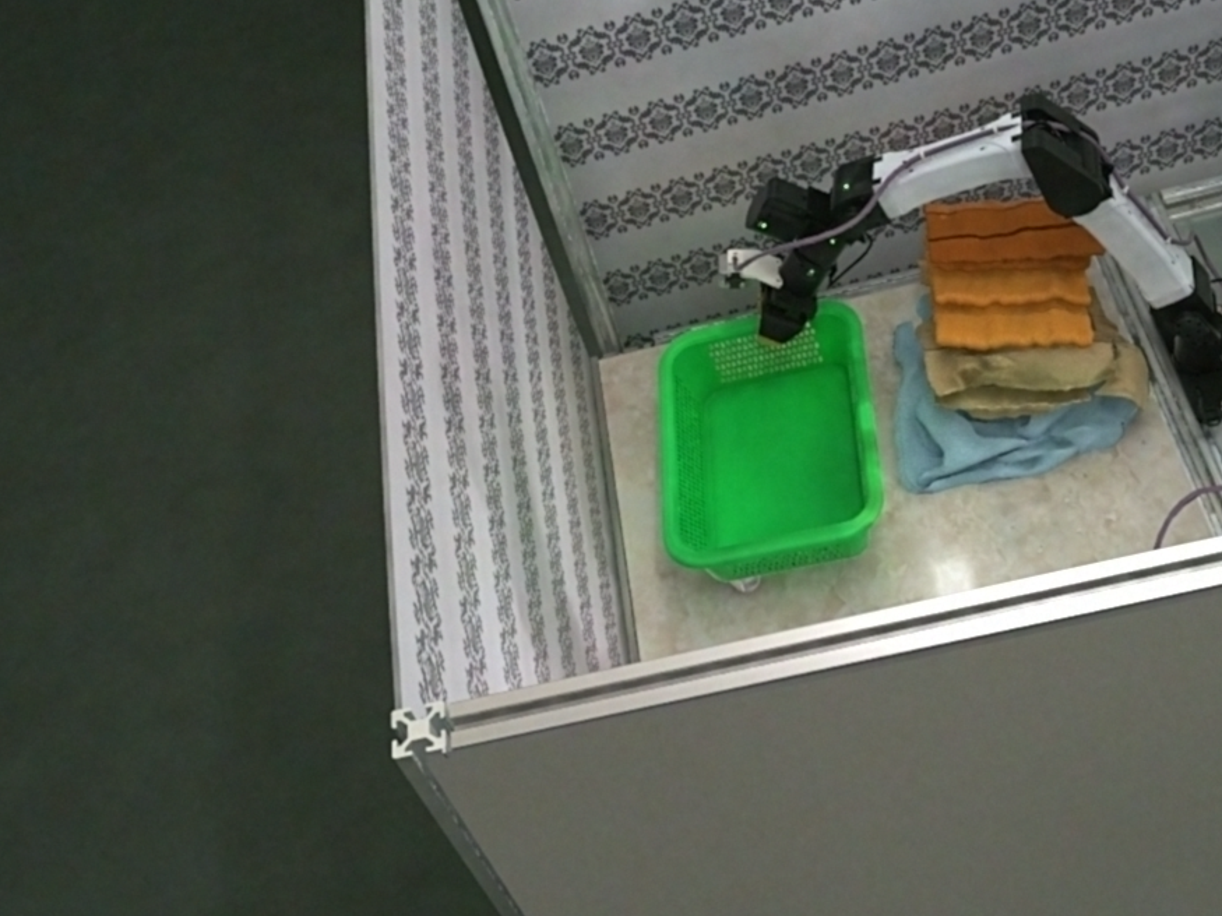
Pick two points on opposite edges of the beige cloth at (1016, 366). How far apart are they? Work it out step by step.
True size ≈ 26.2 cm
Edges: (928, 383), (1135, 345)
Apparent size = √((1135 - 928)² + (383 - 345)²) = 210 px
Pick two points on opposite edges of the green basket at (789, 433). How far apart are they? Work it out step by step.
True size ≈ 26.9 cm
Edges: (660, 455), (875, 428)
Apparent size = √((875 - 660)² + (455 - 428)²) = 217 px
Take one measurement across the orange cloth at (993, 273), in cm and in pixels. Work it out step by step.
True size ≈ 19.5 cm
Edges: (928, 274), (1084, 272)
Apparent size = √((1084 - 928)² + (274 - 272)²) = 156 px
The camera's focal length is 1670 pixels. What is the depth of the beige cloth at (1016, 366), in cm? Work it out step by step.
Distance = focal length · true size / apparent size = 1670 · 26.2 / 210 = 208.4 cm
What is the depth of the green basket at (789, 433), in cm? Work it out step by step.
Distance = focal length · true size / apparent size = 1670 · 26.9 / 217 = 207.0 cm
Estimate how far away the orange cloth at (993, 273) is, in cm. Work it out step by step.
Distance = focal length · true size / apparent size = 1670 · 19.5 / 156 = 208.8 cm
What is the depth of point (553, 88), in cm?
210.3
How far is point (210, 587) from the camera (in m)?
3.365
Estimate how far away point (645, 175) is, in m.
2.228
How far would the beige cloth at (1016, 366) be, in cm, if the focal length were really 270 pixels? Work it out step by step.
Distance = focal length · true size / apparent size = 270 · 26.2 / 210 = 33.7 cm
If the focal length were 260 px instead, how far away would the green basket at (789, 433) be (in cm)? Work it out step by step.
Distance = focal length · true size / apparent size = 260 · 26.9 / 217 = 32.2 cm
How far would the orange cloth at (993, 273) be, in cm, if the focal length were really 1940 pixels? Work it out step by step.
Distance = focal length · true size / apparent size = 1940 · 19.5 / 156 = 242.5 cm
